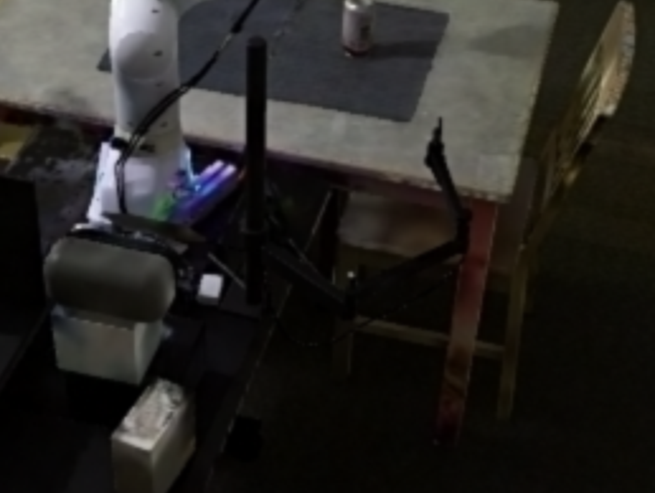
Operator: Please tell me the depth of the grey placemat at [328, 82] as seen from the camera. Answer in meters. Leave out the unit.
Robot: 2.79
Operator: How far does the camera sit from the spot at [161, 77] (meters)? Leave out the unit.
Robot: 2.20
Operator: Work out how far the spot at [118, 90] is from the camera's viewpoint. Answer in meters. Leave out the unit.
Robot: 2.27
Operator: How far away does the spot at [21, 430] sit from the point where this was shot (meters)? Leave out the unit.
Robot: 2.02
